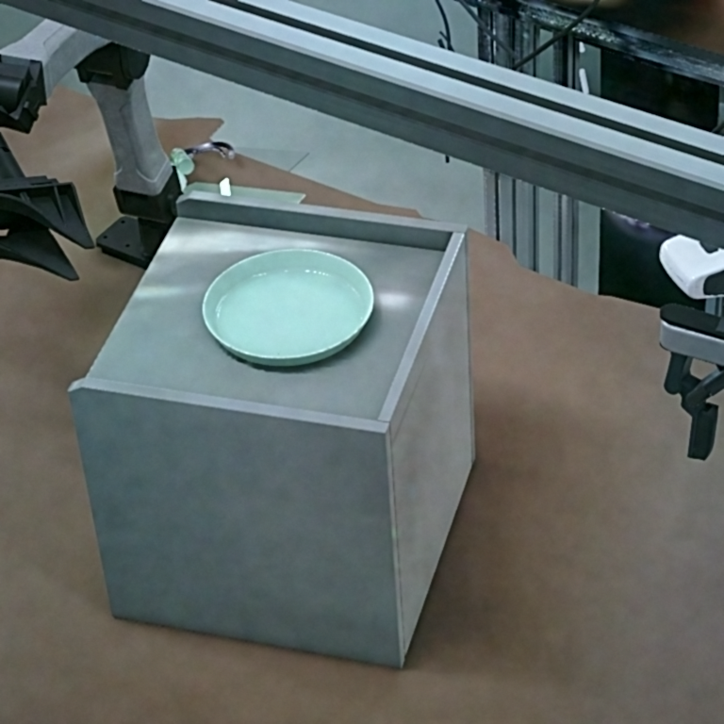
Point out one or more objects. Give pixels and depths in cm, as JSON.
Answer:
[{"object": "mint green plate", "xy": [311, 305], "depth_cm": 228.0}]

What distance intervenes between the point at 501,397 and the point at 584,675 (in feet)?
1.530

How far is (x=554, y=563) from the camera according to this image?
2.425 m

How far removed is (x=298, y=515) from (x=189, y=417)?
16.0cm

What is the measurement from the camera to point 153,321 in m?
2.279

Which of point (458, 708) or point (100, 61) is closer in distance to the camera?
point (458, 708)

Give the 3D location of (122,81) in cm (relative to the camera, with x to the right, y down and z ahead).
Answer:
(-29.8, -34.8, 259.3)

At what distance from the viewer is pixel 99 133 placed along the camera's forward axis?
3144 millimetres

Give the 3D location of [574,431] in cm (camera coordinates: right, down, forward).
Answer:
(26.4, 8.6, 259.1)

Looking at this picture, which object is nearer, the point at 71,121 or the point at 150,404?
the point at 150,404

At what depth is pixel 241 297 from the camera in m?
2.299

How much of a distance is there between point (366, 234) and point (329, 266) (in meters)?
0.071

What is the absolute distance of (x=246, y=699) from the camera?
7.536 feet

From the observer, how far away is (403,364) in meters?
2.157

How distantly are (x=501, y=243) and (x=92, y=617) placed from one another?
2.728ft

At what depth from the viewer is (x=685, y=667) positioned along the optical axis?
229.5cm

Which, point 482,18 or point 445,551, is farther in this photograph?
point 482,18

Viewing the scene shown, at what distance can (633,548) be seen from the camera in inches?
95.90
